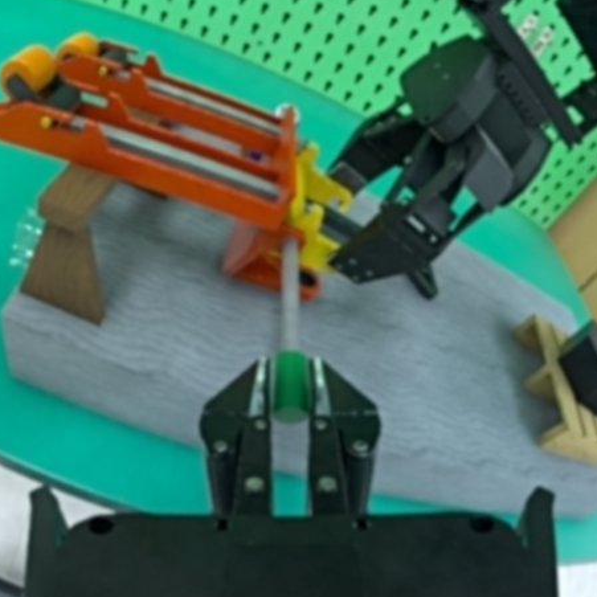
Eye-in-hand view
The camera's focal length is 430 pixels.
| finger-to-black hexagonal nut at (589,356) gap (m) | 0.332 |
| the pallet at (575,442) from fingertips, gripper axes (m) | right by 0.269, down by 0.147, forward by 0.118 |
